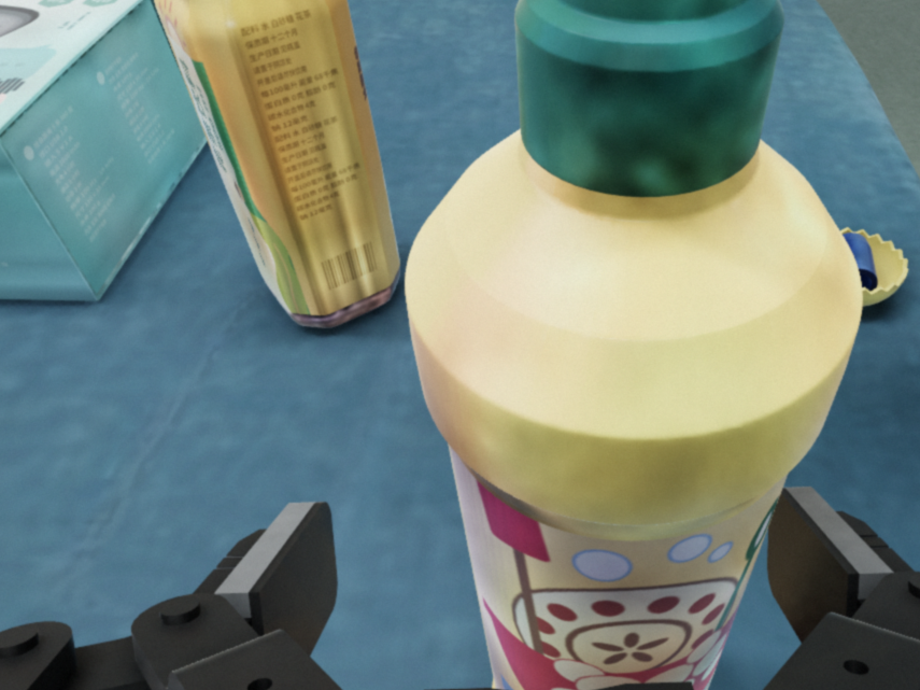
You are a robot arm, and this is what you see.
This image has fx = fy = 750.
Q1. fingertips—the point at (910, 516) distance?
A. 0.745 m B. 0.373 m C. 0.187 m
A1. C.

Q2. from the fingertips, is the point at (199, 416) under 0.4 m away
A. Yes B. No
A2. A.

Q3. Along the gripper's forward direction, how far do the fingertips have left to the point at (243, 529)?
A. 0.122 m B. 0.070 m
A3. A.

Q4. Alignment to the point at (243, 529), two components please: lateral and vertical.
A. left 0.113 m, then up 0.056 m B. right 0.113 m, then down 0.056 m C. left 0.113 m, then down 0.056 m D. right 0.113 m, then up 0.056 m
A4. C.

